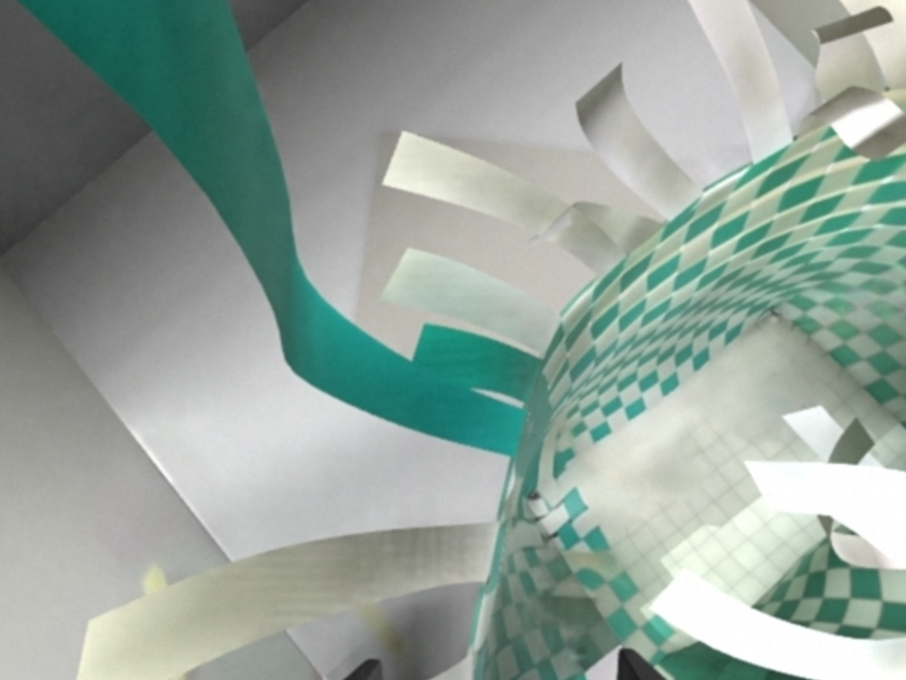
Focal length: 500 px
### Still short of the spot at pixel (x=46, y=32) after the jaws advance 8.8 cm straight ahead?
Yep.

### Still short of the spot at pixel (x=778, y=535) after the jaws advance 9 cm straight ahead?
Yep.

### Sideways, where's the spot at pixel (x=46, y=32) compared to the fingertips? Reply in plain English.
The TCP must translate sideways to align with the spot at pixel (x=46, y=32), by 23.9 cm to the left.

### wrist camera: gripper needs up or down to point at the spot at pixel (x=46, y=32)? Reply in plain English.
In my own camera frame, to point at the spot at pixel (x=46, y=32) I have to go up.

### lateral offset of the spot at pixel (x=778, y=535) from the gripper fingers? Reply in plain English.
The sideways correction needed to align the end effector with the spot at pixel (x=778, y=535) is 16.1 cm to the right.

